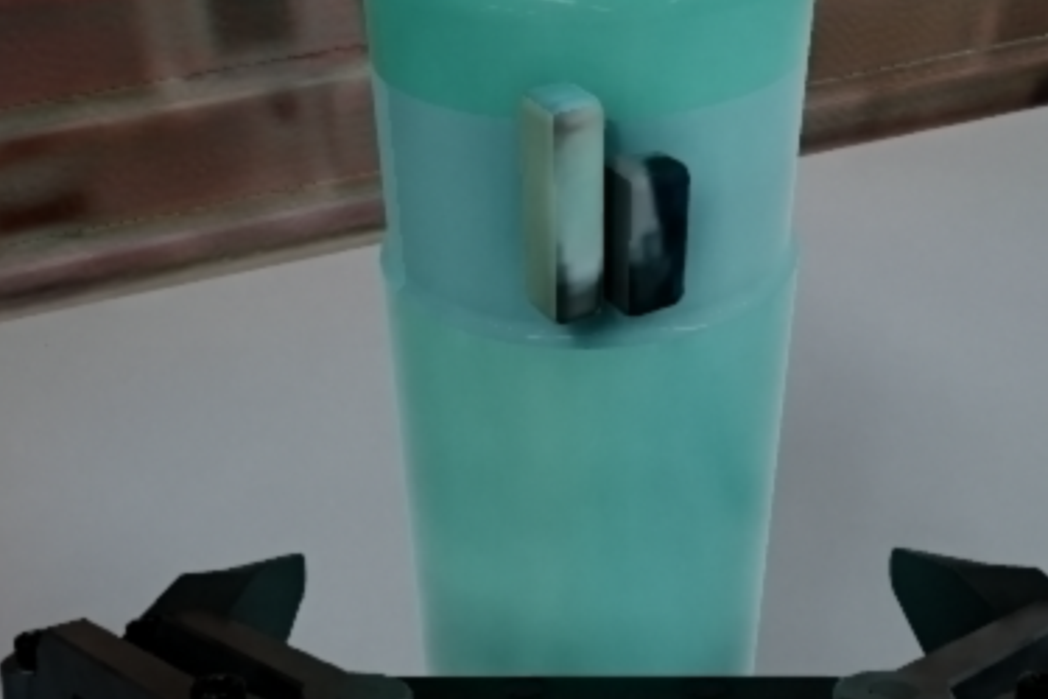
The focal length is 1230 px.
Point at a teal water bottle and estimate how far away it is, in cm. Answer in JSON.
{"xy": [557, 34], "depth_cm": 14.3}
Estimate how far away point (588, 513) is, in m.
0.182
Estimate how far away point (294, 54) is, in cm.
53.8
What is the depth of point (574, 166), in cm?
14.3
